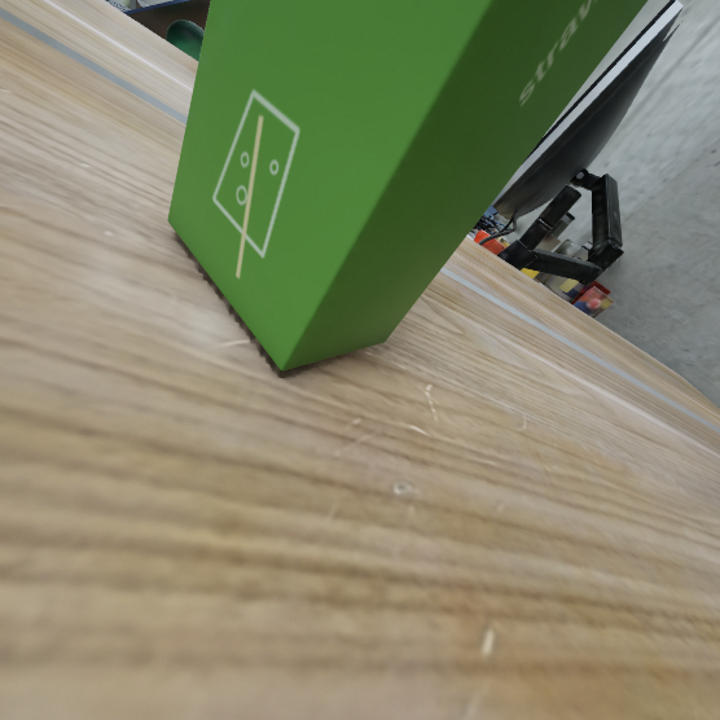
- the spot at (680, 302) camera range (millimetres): 745
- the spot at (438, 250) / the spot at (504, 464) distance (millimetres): 84
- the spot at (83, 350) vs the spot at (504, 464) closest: spot at (83, 350)
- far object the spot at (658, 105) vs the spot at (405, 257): spot at (658, 105)
